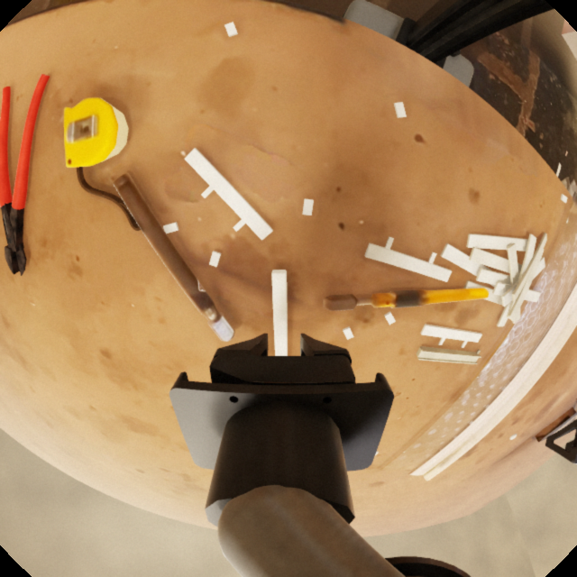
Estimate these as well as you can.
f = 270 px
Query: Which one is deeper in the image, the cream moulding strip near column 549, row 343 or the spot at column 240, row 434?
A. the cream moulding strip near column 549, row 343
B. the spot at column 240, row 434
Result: A
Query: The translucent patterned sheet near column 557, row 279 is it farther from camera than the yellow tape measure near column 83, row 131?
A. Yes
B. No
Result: A
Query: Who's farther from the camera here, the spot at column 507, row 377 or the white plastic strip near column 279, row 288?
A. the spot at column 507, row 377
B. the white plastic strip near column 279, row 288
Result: A
